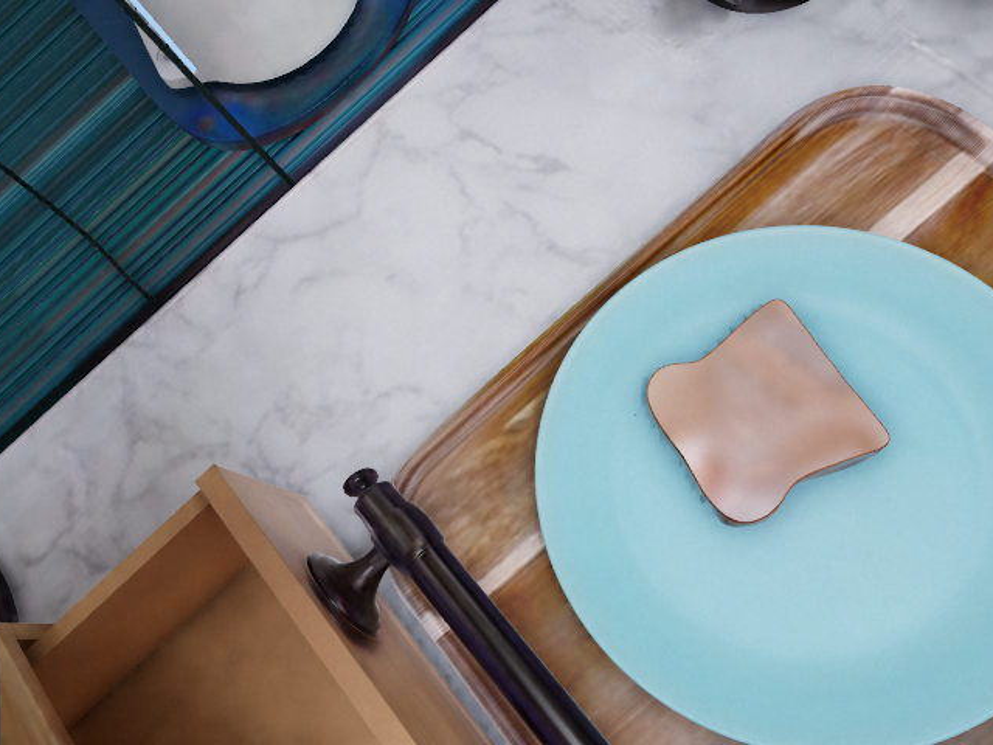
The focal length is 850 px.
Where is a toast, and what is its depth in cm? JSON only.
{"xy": [743, 443], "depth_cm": 41.6}
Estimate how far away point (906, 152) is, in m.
0.45
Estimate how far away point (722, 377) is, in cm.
42.6
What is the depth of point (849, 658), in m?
0.39
